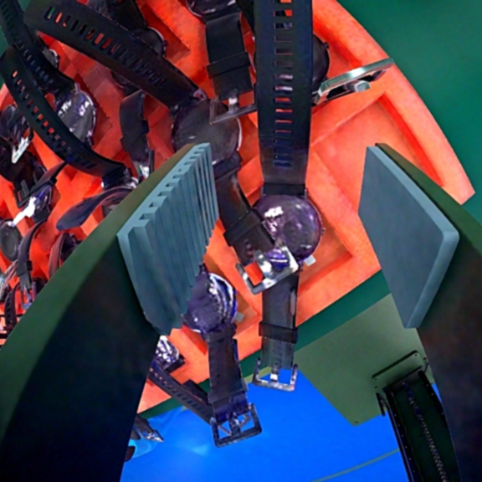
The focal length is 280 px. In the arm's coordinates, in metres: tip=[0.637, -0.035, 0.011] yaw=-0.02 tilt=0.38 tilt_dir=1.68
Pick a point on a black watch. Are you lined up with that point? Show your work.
Black watch: pixel (286, 187)
Where the gripper would land: (291, 178)
Gap right in the picture ≈ -0.003 m
Gap up in the picture ≈ -0.006 m
Picture right, in the arm's axes = (cos(yaw), sin(yaw)) = (cos(-0.02), sin(-0.02)) = (1.000, -0.020)
Picture up, in the arm's axes = (-sin(yaw), cos(yaw)) = (0.020, 1.000)
Move = gap right * picture right + gap up * picture up = -0.003 * (1.000, -0.020) + (-0.006) * (0.020, 1.000) = (-0.003, -0.006) m
Target = tip + move = (0.637, -0.035) + (-0.003, -0.006) = (0.634, -0.041) m
Length of the move = sqrt((-0.003)^2 + (-0.006)^2) = 0.007 m
Lined up (within 0.02 m)? 0.007 < 0.02, so yes
